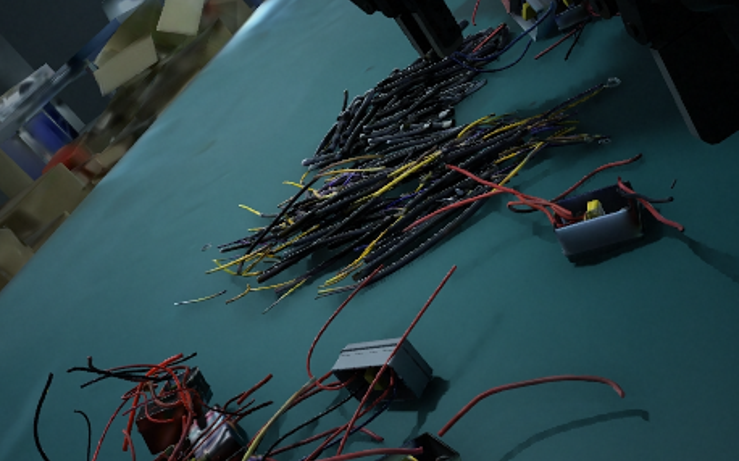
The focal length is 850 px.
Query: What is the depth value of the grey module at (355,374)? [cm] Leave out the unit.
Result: 43.1
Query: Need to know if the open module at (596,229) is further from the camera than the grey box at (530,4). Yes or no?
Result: no
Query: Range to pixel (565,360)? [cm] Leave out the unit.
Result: 37.6
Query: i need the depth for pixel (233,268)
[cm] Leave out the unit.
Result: 69.7
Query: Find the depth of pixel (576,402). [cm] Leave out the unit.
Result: 35.3
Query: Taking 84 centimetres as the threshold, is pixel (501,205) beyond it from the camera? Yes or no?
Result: no
